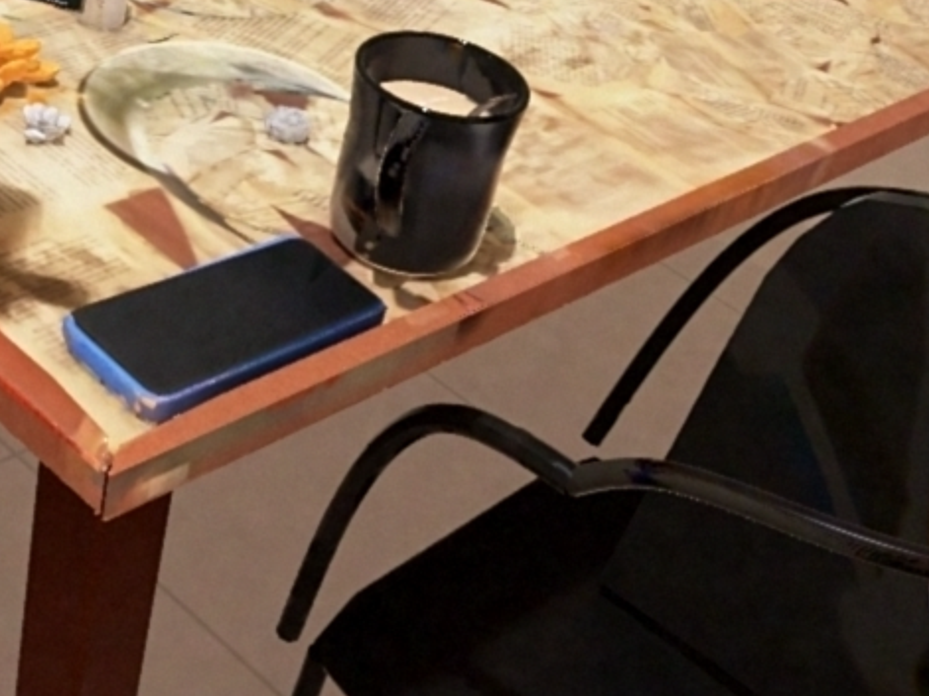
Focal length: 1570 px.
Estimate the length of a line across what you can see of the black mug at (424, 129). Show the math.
Physical size ≈ 12.0 cm
Opposite edges: (379, 268), (455, 37)
Apparent size = √((455 − 379)² + (268 − 37)²) = 243 px
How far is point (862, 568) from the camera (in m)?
0.917
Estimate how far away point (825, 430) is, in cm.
90.5
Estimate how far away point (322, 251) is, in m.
0.740
